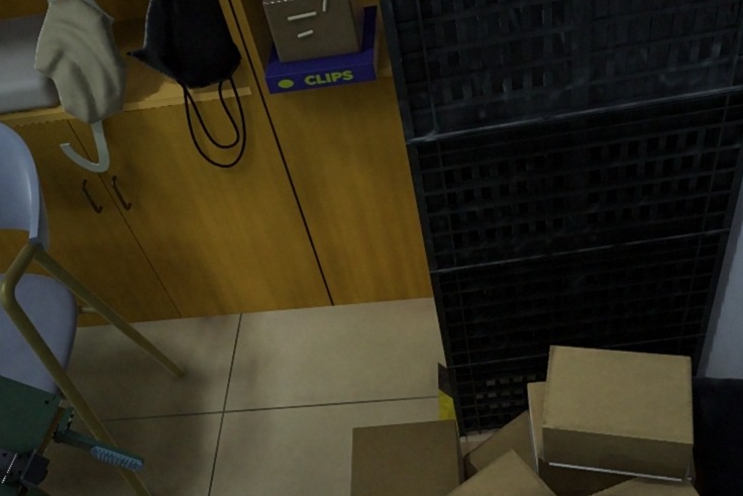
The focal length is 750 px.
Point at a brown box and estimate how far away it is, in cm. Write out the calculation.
Position in the image: (634, 401)
Opposite edges: (543, 407), (692, 419)
Apparent size = sqrt((692 - 543)^2 + (419 - 407)^2) = 149 px
Actual size: about 12.5 cm
Depth = focal length * actual size / apparent size = 750 * 12.5 / 149 = 62.9 cm
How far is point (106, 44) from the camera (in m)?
1.487
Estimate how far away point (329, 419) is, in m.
1.811
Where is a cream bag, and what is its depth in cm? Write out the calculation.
Position in the image: (93, 56)
Opposite edges: (35, 61), (128, 68)
Apparent size = sqrt((128 - 35)^2 + (68 - 61)^2) = 93 px
Actual size: about 19.0 cm
Depth = focal length * actual size / apparent size = 750 * 19.0 / 93 = 153.2 cm
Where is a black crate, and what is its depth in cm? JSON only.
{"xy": [541, 180], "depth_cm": 141.2}
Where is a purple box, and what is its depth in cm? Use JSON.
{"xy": [295, 76], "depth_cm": 147.1}
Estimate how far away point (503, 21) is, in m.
0.979
